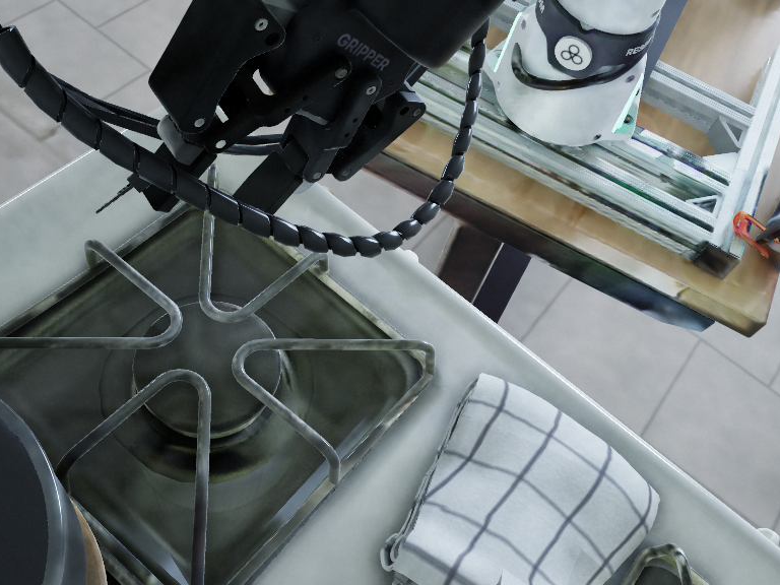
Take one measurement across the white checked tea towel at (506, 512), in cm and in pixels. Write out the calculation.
Physical size ≈ 12.7 cm
Edges: (428, 471), (616, 570)
Size in pixels = √((616 − 428)² + (570 − 471)²) = 212 px
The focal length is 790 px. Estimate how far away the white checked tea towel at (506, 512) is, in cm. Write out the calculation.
Distance = focal length × physical size / size in pixels = 790 × 12.7 / 212 = 47.3 cm
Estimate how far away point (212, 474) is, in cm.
48.4
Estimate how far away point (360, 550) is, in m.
0.466
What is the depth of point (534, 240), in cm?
90.4
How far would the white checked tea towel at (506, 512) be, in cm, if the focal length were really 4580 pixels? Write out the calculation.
Distance = focal length × physical size / size in pixels = 4580 × 12.7 / 212 = 274.4 cm
